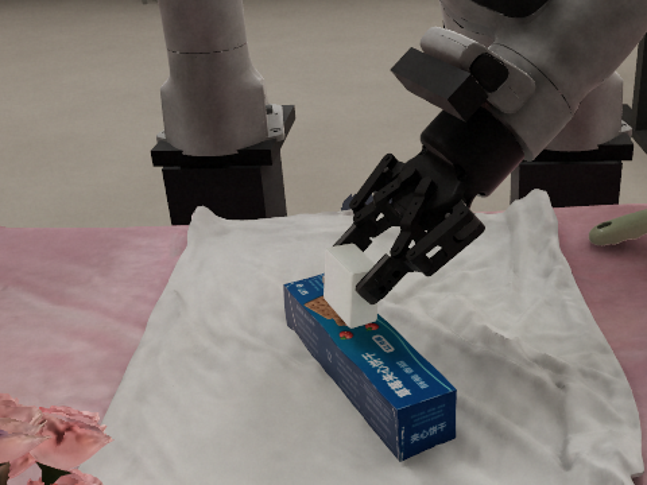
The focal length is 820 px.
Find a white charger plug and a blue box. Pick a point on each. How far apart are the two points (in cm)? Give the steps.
White charger plug: at (340, 266), depth ≈ 63.9 cm
Blue box: at (398, 377), depth ≈ 60.9 cm
Offset in the image plane ≈ 9.5 cm
Depth offset = 63.9 - 60.9 = 3.0 cm
Total distance = sqrt(offset in the image plane^2 + depth offset^2) = sqrt(9.5^2 + 3.0^2) = 10.0 cm
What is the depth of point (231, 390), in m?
0.676
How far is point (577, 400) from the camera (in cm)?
63.6
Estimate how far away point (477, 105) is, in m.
0.590
